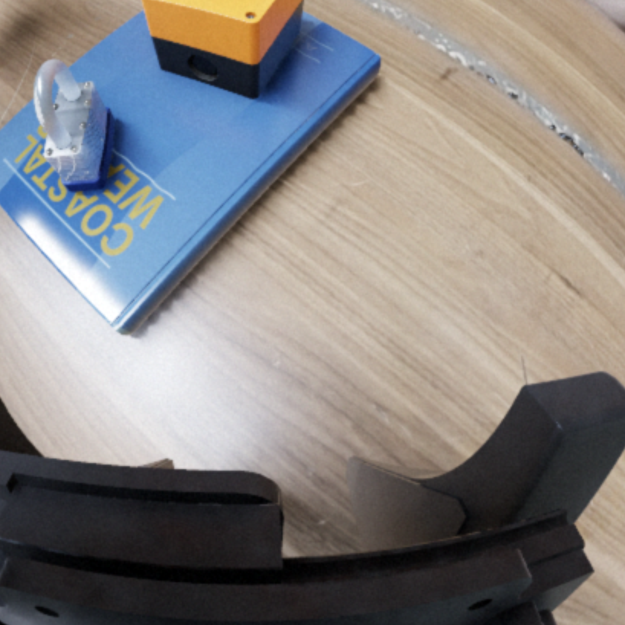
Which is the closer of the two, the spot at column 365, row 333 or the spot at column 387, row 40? spot at column 365, row 333
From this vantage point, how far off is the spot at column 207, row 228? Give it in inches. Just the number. 8.5
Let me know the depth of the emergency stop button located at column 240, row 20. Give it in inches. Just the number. 6.7
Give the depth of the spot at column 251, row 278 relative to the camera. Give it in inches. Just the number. 9.4
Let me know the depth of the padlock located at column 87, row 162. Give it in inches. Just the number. 7.3
